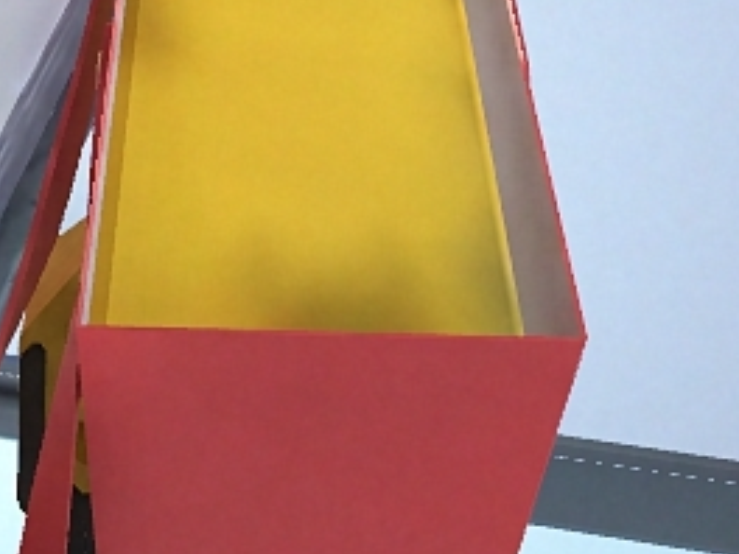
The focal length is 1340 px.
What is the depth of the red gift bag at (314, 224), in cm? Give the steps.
Real size ≈ 7.2 cm
Edges: (53, 146), (578, 304)
Size in the image = √((578 - 53)² + (304 - 146)²) = 548 px
Depth = focal length × real size / size in the image = 1340 × 7.2 / 548 = 17.6 cm
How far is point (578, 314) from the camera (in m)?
0.146
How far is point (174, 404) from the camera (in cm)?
15.2
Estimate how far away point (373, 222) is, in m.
0.162
